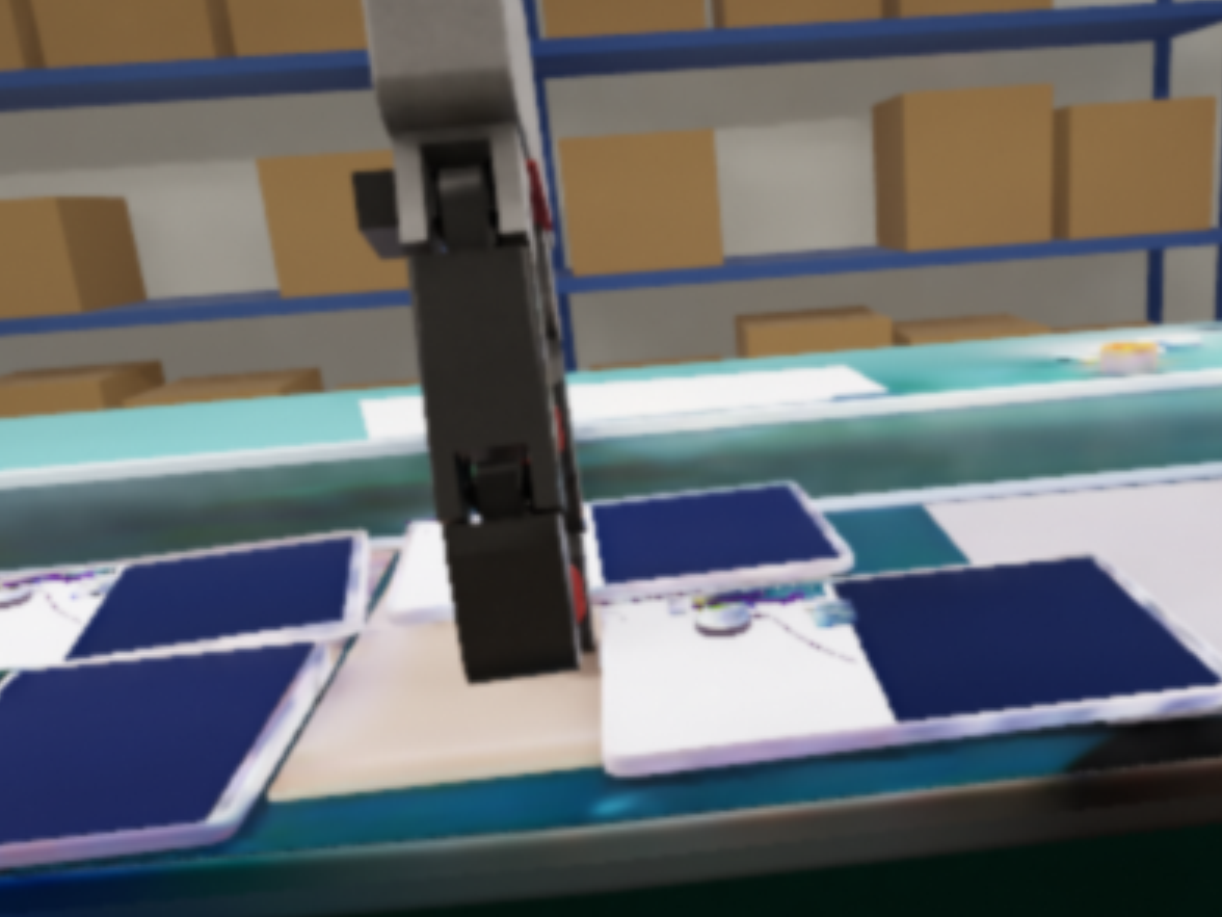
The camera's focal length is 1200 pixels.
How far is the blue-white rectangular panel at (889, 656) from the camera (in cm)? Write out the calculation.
True span ~ 25.2 cm
Opposite edges: (602, 691), (1180, 621)
Span in the image = sqrt((1180 - 602)**2 + (691 - 621)**2) = 582 px
Distance from the camera = focal length * true span / span in the image = 1200 * 25.2 / 582 = 52.0 cm
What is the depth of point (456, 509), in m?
0.391
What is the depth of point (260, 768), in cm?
44.7
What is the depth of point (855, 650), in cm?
51.4
